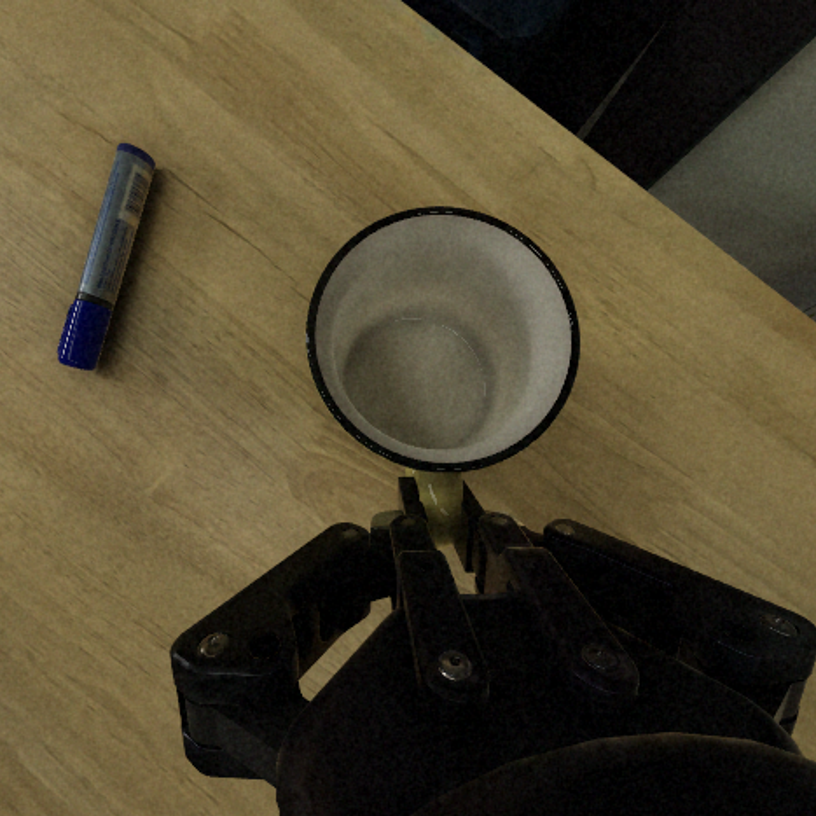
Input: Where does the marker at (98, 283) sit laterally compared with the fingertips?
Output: 0.169 m to the left
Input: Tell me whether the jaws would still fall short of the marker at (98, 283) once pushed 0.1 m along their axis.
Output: no
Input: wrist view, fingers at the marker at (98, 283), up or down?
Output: up
